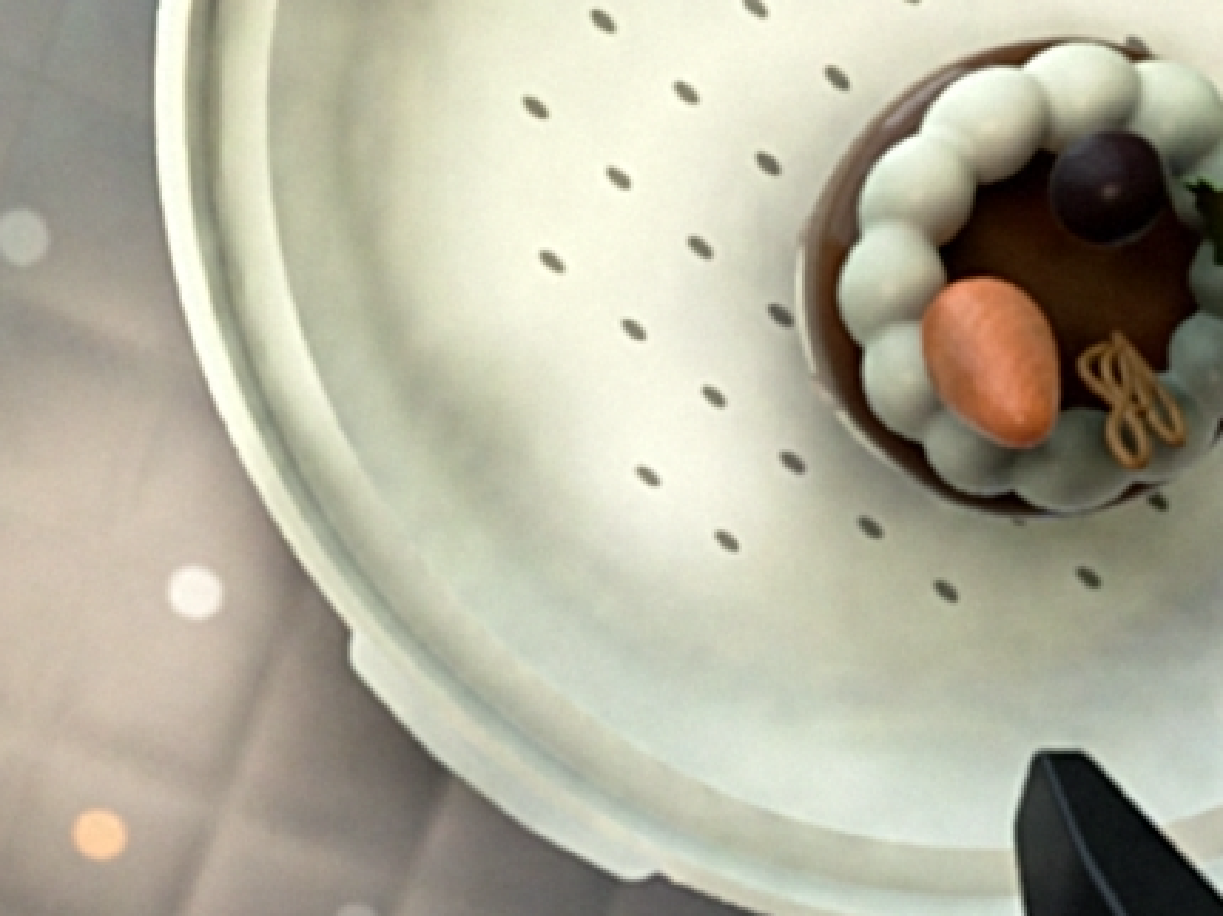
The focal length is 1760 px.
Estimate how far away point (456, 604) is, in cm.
24.9
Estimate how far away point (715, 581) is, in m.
0.289
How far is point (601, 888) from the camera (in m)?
0.303
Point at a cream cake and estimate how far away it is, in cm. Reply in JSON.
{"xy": [1048, 357], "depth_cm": 21.4}
